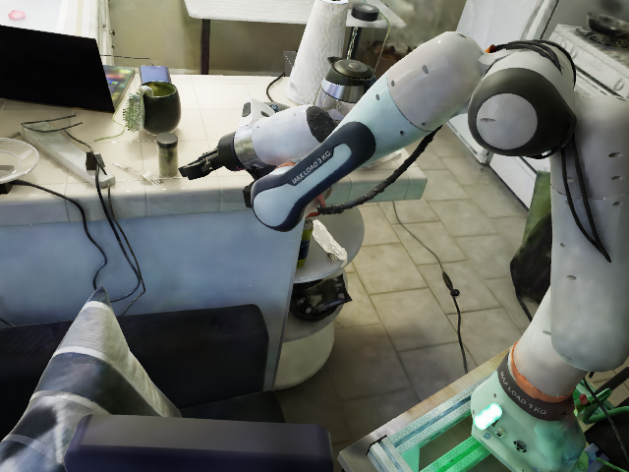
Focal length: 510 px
sensor-to-white power strip near <42, 140> distance (millimetres) = 1098
sensor-to-snack packet near <307, 300> distance (millimetres) = 1633
sensor-to-laptop near <54, 75> distance (millimetres) = 1163
sensor-to-surface at <604, 344> distance (millimetres) = 652
sensor-to-surface at <43, 117> distance (millimetres) = 1212
sensor-to-surface at <244, 270> distance (millimetres) = 1307
depth to the surface at <171, 229> (millimetres) = 1149
measured depth of the surface at <46, 468> (millimetres) = 770
